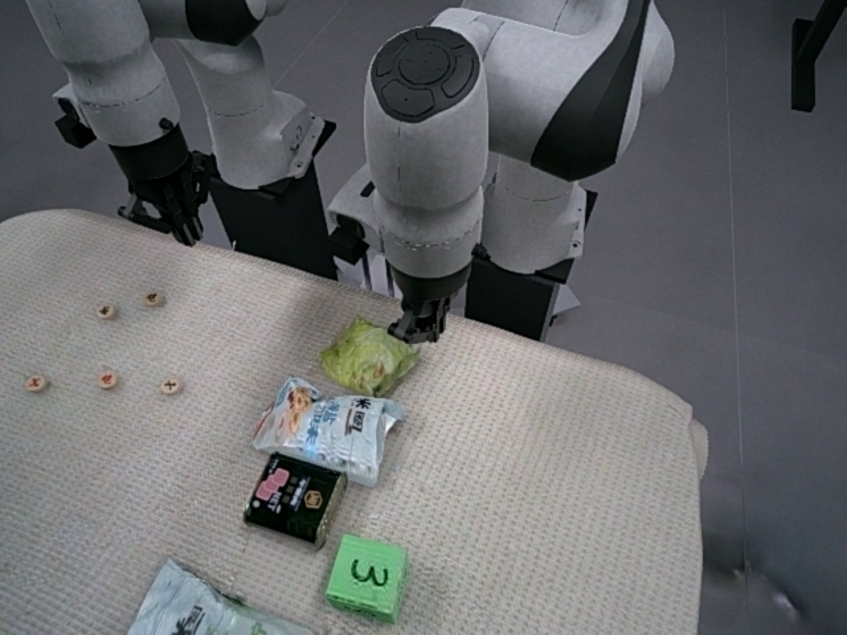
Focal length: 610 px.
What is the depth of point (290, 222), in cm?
114.2
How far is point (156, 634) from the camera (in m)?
0.65
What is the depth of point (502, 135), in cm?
45.5
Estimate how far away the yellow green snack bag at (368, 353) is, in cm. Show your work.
Physical span ≈ 9.3 cm
Endpoints: (348, 387), (383, 329)
Span in pixels = √((383 - 348)² + (387 - 329)²) = 68 px
Depth = focal length · physical span / span in pixels = 610 · 9.3 / 68 = 83.4 cm
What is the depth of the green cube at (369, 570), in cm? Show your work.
Physical span ≈ 8.1 cm
Endpoints: (358, 614), (377, 541)
Span in pixels = √((377 - 358)² + (614 - 541)²) = 75 px
Depth = focal length · physical span / span in pixels = 610 · 8.1 / 75 = 65.9 cm
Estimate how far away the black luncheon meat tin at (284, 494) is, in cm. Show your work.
Physical span ≈ 10.4 cm
Endpoints: (255, 485), (337, 512)
Span in pixels = √((337 - 255)² + (512 - 485)²) = 86 px
Depth = focal length · physical span / span in pixels = 610 · 10.4 / 86 = 73.8 cm
